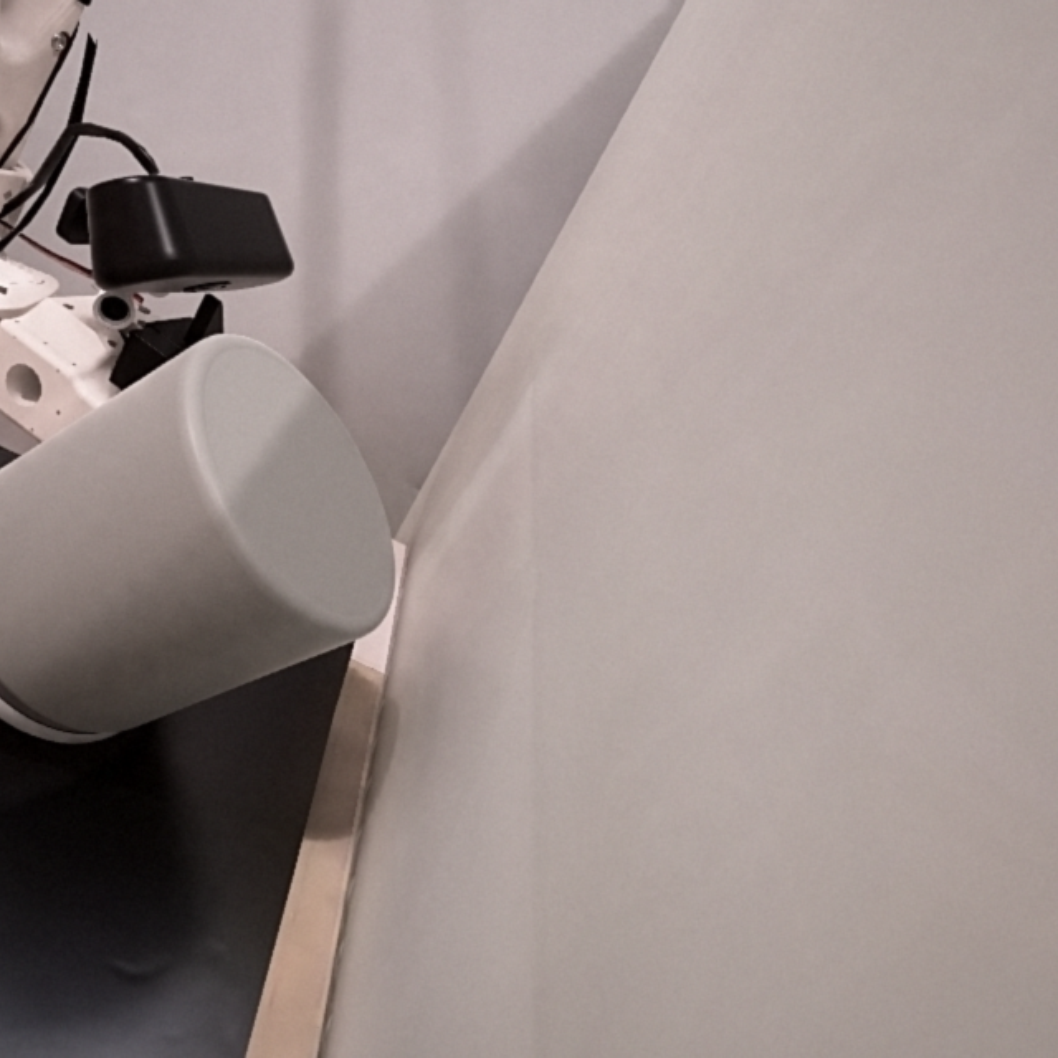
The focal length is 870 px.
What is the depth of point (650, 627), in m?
0.155
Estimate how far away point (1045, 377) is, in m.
0.093
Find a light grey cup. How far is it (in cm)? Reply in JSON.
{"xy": [179, 529], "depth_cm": 20.4}
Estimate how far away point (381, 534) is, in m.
0.274
